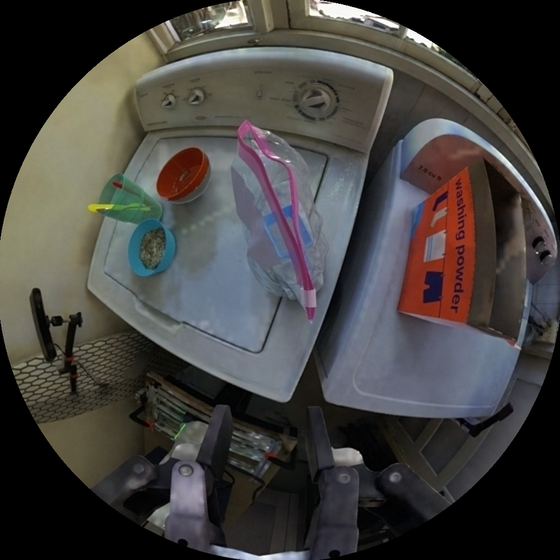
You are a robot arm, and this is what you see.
Hey, which is nearer the camera, point 181,128 or point 351,222?

point 351,222

Given the clear plastic bag @ 258,205 and point 418,185, return the one farther from the camera.

point 418,185

How far from the camera would you say the orange bowl @ 184,162 is?

about 33.2 centimetres

Report the point-to-point distance between the orange box @ 453,259 and the orange bowl @ 184,162.

about 51.7 centimetres

Please verify whether the lens is less than 10 centimetres from the orange box @ 453,259.

no

Of the green plastic cup @ 127,198 and the blue plastic bowl @ 135,240, which is a longer way from the camera?

the blue plastic bowl

Please report the distance between the lens and point 189,93.

about 27.9 centimetres

For this photo, is the large washer dial @ 310,106 or point 180,341 closer to the camera?

the large washer dial @ 310,106

